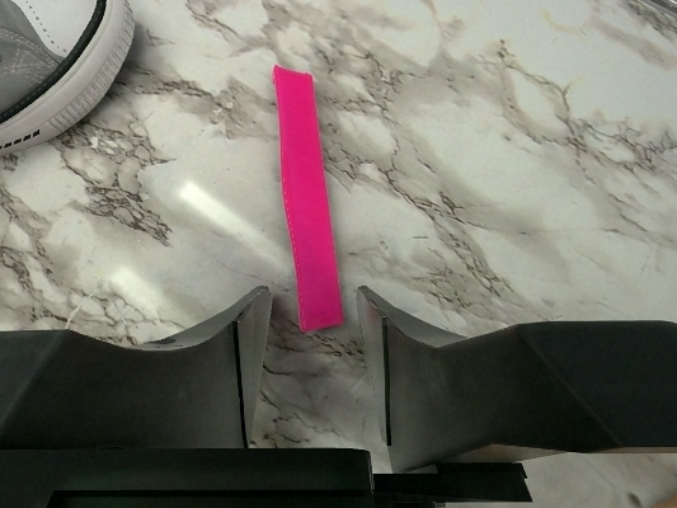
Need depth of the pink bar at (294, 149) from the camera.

The range from the camera to the pink bar at (294, 149) is 0.155 m.

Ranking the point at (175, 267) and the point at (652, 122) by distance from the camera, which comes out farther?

Seen from the camera, of the point at (175, 267) and the point at (652, 122) the further one is the point at (652, 122).

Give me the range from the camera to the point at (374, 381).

The distance between the lens and the point at (374, 381) is 0.118 m.

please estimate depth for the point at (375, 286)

The estimated depth of the point at (375, 286) from the camera is 0.164 m.

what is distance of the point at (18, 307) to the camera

The point at (18, 307) sits 0.144 m from the camera.

